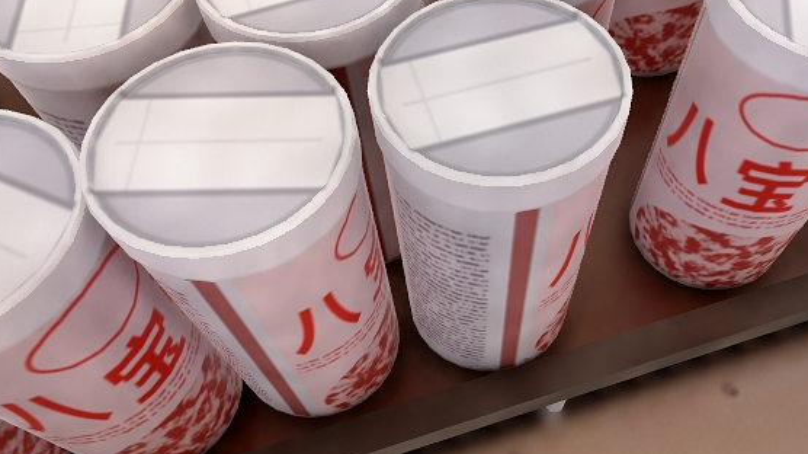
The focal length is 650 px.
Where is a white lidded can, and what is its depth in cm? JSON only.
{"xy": [273, 285], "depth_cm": 16.0}
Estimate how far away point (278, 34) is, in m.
0.171
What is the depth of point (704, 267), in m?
0.254
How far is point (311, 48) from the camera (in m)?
0.173
